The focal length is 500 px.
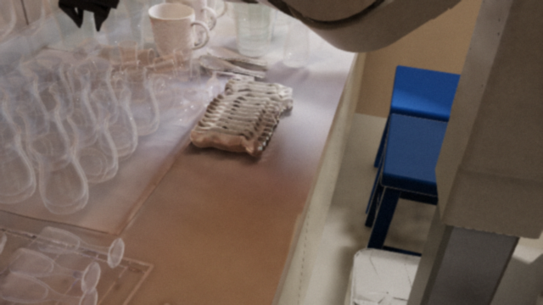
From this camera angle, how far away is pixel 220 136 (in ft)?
2.296

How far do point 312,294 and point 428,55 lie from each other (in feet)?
4.033

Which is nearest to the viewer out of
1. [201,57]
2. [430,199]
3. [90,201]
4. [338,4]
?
[338,4]

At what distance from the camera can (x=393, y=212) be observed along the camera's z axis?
53.27 inches

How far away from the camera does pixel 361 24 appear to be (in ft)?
1.267

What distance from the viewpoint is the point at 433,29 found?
2139mm

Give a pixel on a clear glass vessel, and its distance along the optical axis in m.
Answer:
(62,172), 0.553 m

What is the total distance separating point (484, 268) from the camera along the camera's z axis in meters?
0.895

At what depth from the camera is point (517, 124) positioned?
2.302 feet

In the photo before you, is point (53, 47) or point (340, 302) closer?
point (53, 47)

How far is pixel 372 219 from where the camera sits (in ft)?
5.722

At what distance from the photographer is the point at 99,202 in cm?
60.6

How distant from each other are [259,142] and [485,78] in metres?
0.324

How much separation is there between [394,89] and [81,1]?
115.2 centimetres

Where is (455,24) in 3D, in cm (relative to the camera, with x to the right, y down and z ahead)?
(76.7, -53.3, 210.7)

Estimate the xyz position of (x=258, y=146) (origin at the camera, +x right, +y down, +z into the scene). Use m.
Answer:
(-0.018, -0.008, 0.688)

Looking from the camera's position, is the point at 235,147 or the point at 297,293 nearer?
the point at 235,147

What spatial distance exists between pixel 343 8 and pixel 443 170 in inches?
22.64

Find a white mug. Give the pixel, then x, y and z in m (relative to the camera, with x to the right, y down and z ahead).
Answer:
[181,20], at (-0.158, -0.231, 0.884)

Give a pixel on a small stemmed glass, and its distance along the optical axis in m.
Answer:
(57, 241), 0.521 m
